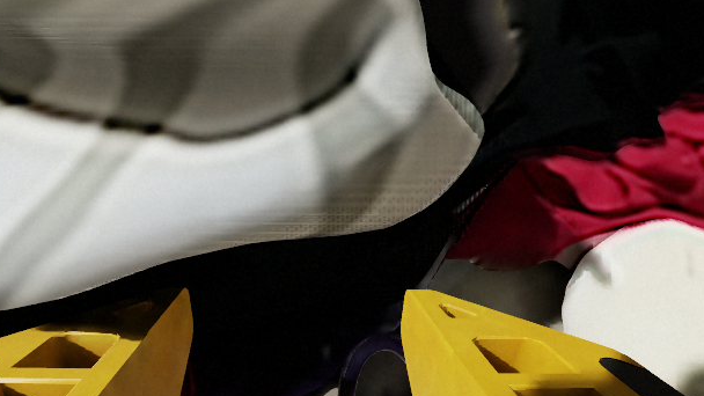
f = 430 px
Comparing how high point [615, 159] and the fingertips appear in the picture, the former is higher.
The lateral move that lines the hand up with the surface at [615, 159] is 11.2 centimeters to the right.
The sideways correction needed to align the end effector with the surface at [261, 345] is 1.1 centimeters to the left.
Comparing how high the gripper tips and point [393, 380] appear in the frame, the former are higher.
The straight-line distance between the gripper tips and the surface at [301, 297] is 3.1 centimeters.
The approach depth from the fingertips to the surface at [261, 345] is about 2.2 centimeters.
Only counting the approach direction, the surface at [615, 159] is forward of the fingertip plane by 6.6 centimeters.
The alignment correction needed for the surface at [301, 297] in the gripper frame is 0.2 centimeters to the right and 2.1 centimeters down.
